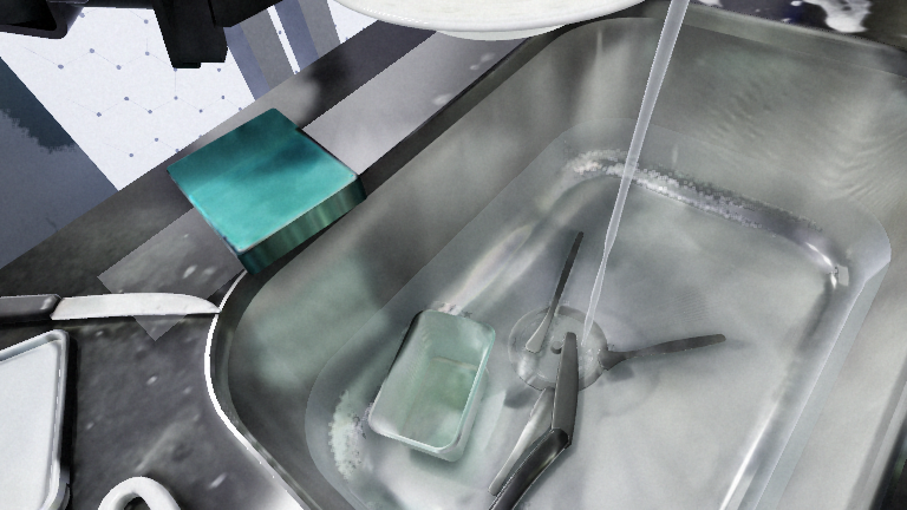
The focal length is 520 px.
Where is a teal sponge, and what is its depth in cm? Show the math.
Position in the image: (298, 183)
Edges: (207, 223), (322, 145)
Apparent size = sqrt((322 - 207)**2 + (223 - 145)**2) = 139 px
True size ~ 8.5 cm
Depth = focal length * true size / apparent size = 520 * 8.5 / 139 = 31.8 cm
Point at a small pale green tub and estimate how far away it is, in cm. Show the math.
Position in the image: (438, 374)
Edges: (411, 448), (456, 315)
Apparent size = sqrt((456 - 411)**2 + (448 - 315)**2) = 140 px
True size ~ 10.6 cm
Depth = focal length * true size / apparent size = 520 * 10.6 / 140 = 39.4 cm
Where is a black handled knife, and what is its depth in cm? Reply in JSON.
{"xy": [529, 470], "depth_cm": 37.3}
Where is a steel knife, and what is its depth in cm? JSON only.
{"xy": [110, 307], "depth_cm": 29.4}
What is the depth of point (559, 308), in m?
0.468
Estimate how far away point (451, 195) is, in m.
0.426
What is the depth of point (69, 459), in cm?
24.4
